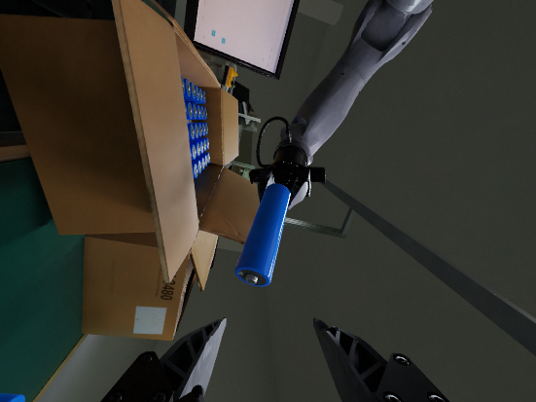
For a straight-on approach to the open brown cardboard box located at 92,179, shift the end effector 25 cm to the left and 12 cm up.
The gap from the gripper tips to pixel 318,172 is around 25 cm.
With the gripper as reference, pixel 181,250 sits to the left.
Seen from the hand camera, aiming at pixel 181,250 calls for a shift up.
For the fingertips to be even with the open brown cardboard box located at 92,179, the arm must advance 13 cm.
